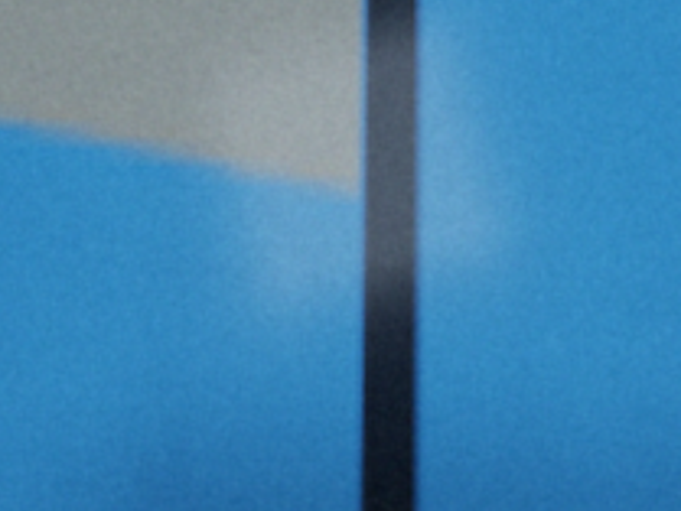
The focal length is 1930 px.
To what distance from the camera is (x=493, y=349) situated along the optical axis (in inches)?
2.35

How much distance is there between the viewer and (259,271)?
0.060 meters

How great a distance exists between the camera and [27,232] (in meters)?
0.060

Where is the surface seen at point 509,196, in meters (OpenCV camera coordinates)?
(0.005, -0.002, 0.061)

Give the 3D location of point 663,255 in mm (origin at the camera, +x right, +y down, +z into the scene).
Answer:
(10, 0, 60)

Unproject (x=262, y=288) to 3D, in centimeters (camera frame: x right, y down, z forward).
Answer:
(-0.2, 0.1, 6.0)

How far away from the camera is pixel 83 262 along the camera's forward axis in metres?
0.060

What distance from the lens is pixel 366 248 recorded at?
0.060 m

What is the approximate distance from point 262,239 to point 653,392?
0.51 inches

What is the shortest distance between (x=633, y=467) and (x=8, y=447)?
0.062 feet

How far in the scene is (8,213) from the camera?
0.060 m

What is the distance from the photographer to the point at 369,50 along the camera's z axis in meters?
0.062

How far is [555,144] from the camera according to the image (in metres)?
0.061

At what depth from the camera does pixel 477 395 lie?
59 mm
